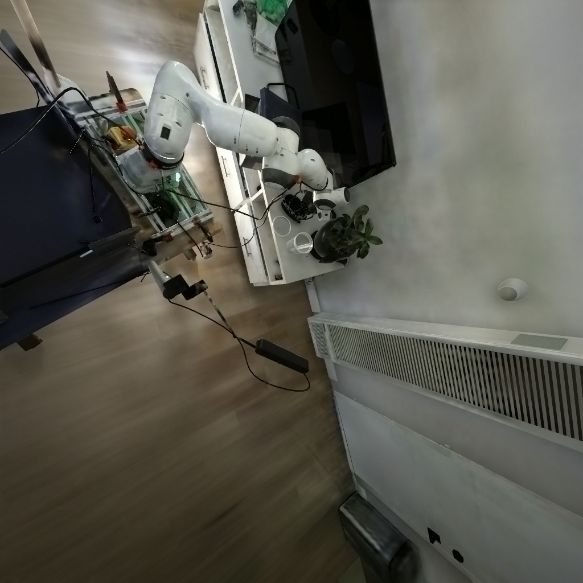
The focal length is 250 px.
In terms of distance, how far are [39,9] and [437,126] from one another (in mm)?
2219

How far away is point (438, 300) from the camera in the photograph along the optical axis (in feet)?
4.137

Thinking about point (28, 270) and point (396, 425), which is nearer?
point (28, 270)

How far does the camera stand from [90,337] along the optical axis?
4.830 feet

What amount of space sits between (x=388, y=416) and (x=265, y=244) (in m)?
1.526

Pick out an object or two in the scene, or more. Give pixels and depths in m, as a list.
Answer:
- clear plastic tub [304, 241]: 1.417 m
- potted plant [345, 237]: 1.379 m

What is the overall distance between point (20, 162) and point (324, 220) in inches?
44.95

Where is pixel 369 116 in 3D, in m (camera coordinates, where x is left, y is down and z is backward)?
(-0.328, -0.734, -1.040)

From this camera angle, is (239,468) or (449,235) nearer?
(449,235)

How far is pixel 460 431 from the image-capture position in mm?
1368

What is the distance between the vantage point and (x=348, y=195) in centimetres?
116.8

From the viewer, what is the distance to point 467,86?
931 millimetres

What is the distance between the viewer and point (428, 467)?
162.8 cm

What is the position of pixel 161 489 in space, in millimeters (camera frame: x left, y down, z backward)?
(864, 1314, -1647)

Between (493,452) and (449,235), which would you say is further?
(493,452)

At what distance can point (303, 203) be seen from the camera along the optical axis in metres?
1.230

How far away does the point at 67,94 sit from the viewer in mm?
870

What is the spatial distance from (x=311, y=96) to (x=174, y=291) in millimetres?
1246
